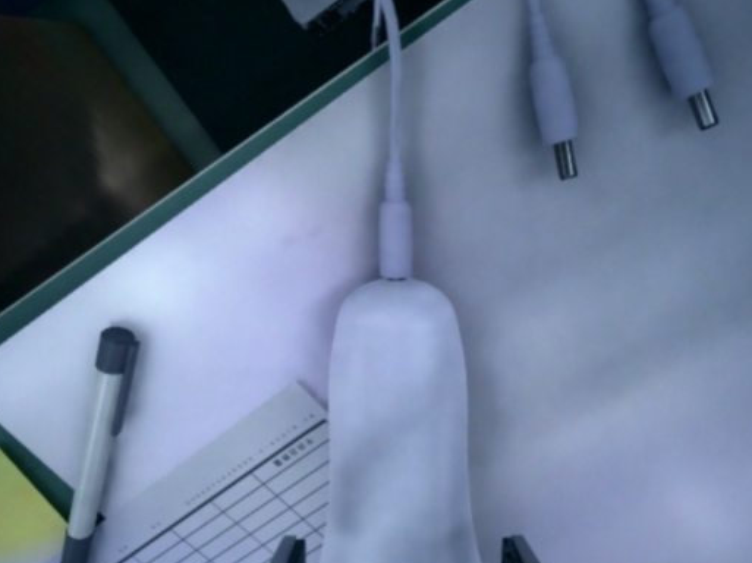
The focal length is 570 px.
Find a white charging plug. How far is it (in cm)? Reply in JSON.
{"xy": [396, 216], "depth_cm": 17.7}
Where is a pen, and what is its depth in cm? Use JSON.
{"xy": [118, 361], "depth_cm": 20.2}
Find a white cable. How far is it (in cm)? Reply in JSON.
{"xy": [396, 79], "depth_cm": 16.6}
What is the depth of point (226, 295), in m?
0.20
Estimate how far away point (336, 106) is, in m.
0.18
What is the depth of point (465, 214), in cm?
19.1
